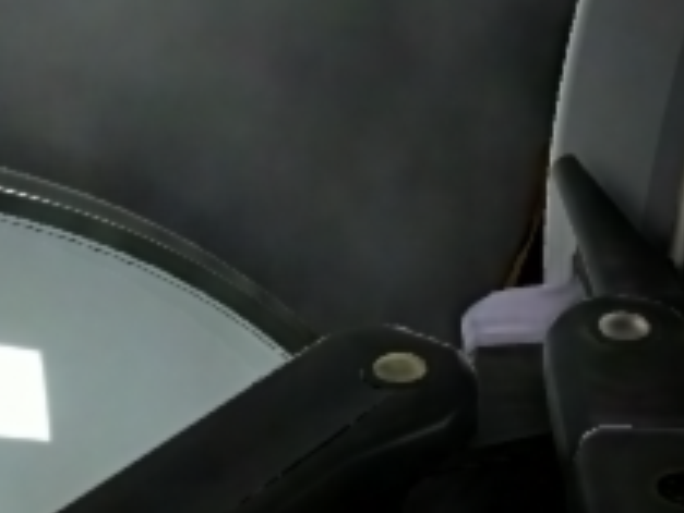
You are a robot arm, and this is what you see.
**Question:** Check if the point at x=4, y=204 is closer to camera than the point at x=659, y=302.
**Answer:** nope

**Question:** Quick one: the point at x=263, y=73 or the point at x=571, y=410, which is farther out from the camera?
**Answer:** the point at x=263, y=73

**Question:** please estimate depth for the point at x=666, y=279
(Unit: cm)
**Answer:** 14.0 cm

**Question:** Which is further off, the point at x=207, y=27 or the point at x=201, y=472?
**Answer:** the point at x=207, y=27

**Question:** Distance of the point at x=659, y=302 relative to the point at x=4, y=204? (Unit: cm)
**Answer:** 6.6 cm

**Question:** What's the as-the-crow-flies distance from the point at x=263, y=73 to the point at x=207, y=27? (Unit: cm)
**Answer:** 1.0 cm

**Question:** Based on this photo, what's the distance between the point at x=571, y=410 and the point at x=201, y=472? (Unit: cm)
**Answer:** 2.8 cm

